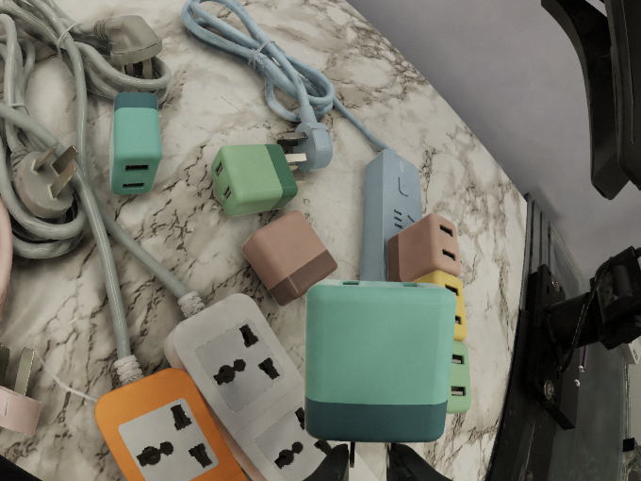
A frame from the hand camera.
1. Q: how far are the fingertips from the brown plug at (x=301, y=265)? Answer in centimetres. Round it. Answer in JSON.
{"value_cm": 12}
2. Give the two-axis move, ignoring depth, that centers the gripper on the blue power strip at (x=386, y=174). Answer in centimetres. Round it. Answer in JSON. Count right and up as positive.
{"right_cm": 2, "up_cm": 4}
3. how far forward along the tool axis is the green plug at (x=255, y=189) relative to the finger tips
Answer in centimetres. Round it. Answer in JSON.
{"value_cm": 13}
